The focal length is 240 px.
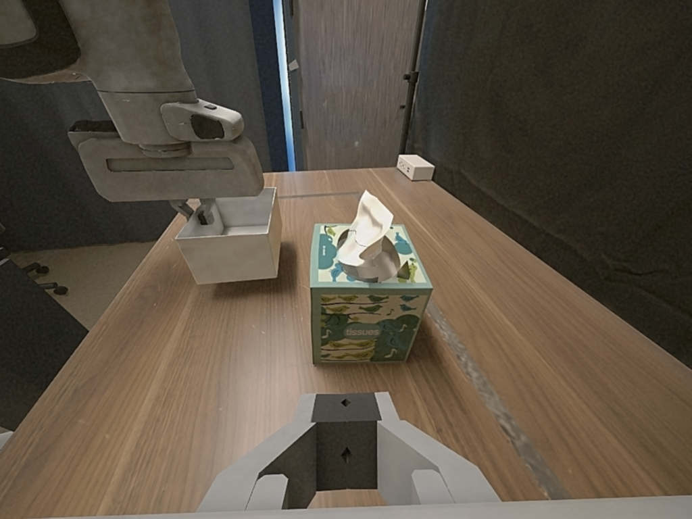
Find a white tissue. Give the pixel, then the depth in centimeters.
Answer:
(351, 248), 22.9 centimeters

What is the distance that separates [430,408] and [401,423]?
0.756ft

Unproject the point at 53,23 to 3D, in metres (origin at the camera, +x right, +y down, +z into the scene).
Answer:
(-0.233, -0.187, 0.188)

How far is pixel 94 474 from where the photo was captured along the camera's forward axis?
20.2cm

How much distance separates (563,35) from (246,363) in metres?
0.680

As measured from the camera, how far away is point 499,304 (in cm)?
36.3

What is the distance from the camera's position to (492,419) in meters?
0.241

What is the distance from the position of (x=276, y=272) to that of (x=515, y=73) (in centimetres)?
58.5

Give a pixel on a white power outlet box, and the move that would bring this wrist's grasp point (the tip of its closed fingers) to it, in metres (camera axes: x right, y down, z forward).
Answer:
[415, 167], offset (0.222, -0.344, 0.666)

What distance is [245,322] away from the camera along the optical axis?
0.328 meters

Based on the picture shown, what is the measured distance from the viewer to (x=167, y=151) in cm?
27.2

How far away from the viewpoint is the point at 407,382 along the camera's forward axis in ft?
0.879

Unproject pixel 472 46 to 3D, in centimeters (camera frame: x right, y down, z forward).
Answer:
(29.8, -50.0, 55.6)

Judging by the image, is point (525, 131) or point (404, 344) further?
point (525, 131)

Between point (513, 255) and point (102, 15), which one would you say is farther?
point (513, 255)

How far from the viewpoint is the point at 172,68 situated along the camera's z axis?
240 mm

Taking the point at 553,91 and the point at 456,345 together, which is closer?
the point at 456,345

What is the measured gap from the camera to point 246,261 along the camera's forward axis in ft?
1.062

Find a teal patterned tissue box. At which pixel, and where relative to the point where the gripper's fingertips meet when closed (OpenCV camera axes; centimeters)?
(353, 332), offset (0.8, 2.3, 16.3)

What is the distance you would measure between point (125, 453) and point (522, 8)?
0.851 meters
